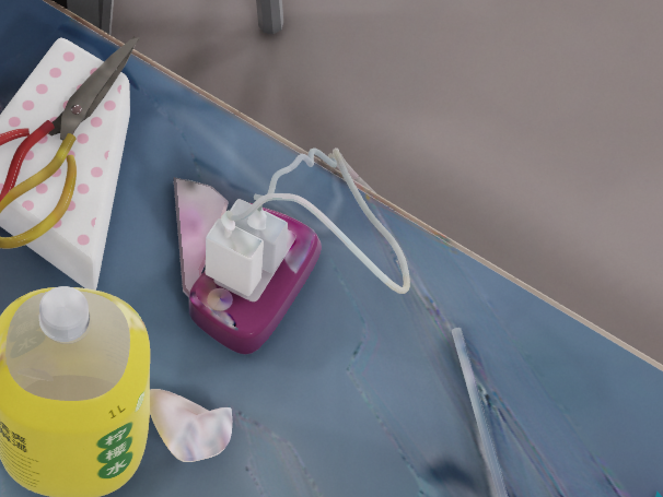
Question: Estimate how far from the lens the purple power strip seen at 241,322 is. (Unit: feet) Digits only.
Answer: 7.7

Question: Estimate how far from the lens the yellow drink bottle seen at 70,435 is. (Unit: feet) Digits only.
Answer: 7.2

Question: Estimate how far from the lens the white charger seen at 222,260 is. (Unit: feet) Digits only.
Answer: 7.6

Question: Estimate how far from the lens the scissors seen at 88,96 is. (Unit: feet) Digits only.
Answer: 7.8

